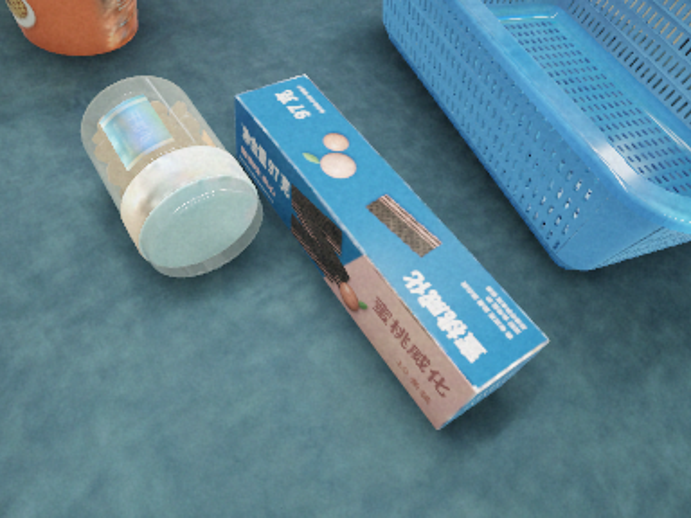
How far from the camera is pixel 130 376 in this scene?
0.828 feet

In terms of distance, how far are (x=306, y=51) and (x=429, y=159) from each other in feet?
0.477

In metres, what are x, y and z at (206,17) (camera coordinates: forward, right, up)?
(0.438, -0.118, 0.203)

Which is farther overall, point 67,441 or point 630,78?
point 630,78

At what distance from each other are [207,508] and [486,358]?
13.8cm

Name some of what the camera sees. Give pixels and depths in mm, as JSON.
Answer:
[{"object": "blue basket", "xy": [618, 227], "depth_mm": 278}, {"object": "blue cookie box", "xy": [305, 155], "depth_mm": 287}, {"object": "clear jar", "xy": [112, 144], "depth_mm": 261}]

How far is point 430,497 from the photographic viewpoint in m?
0.247

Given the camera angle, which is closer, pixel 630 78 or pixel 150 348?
pixel 150 348

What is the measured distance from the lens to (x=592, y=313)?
12.93 inches

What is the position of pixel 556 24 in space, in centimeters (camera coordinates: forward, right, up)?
(52.7, 20.8, 23.2)

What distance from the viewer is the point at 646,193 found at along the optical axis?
0.782ft

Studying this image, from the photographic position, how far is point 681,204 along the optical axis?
0.238 metres

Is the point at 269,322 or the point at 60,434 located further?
the point at 269,322

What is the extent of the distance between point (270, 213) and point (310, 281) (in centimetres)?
5.5

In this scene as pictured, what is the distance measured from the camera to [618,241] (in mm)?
289

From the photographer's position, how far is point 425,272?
0.838 feet

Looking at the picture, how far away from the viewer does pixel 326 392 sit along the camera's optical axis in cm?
26.7

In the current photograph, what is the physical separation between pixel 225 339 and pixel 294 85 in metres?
0.159
